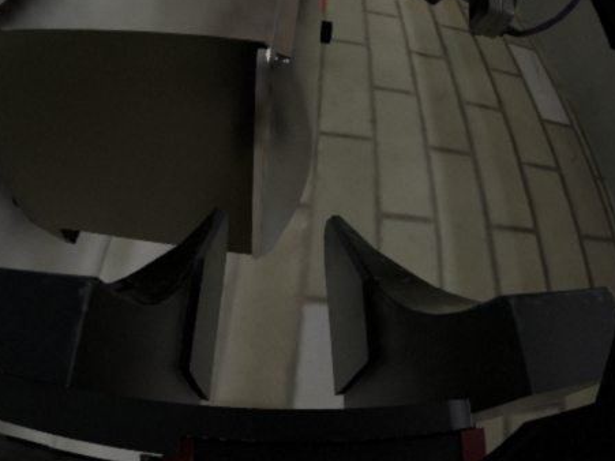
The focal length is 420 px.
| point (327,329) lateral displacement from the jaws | right by 4.9 centimeters |
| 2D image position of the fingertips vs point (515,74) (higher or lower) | lower |
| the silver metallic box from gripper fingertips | 4.6 centimeters |
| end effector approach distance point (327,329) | 3.4 centimeters |
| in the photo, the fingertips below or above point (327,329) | above |
